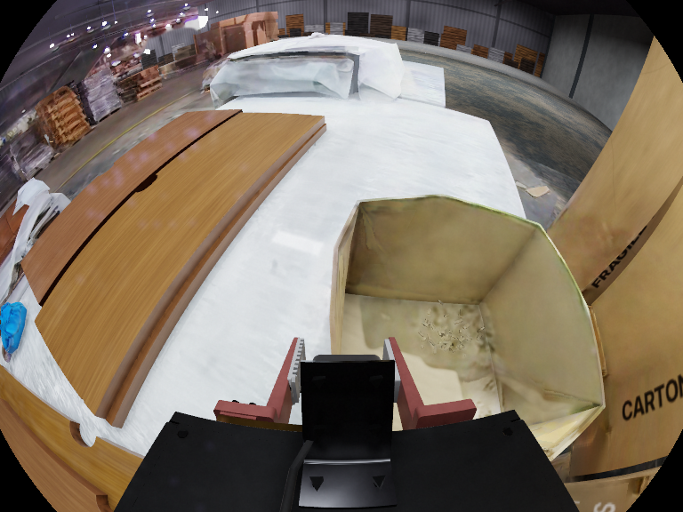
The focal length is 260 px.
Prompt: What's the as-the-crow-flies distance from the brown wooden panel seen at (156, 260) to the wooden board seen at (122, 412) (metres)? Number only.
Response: 0.248

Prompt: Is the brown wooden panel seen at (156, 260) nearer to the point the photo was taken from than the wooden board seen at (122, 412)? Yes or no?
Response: no

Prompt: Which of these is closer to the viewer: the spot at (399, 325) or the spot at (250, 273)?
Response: spot at (399, 325)

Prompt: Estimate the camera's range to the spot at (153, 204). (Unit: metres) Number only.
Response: 0.457

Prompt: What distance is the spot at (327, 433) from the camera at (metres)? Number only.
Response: 0.066

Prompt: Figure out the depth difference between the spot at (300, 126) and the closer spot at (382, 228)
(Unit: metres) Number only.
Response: 0.380

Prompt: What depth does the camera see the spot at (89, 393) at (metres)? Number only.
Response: 0.209

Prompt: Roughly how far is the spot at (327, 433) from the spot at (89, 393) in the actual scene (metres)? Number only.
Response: 0.399

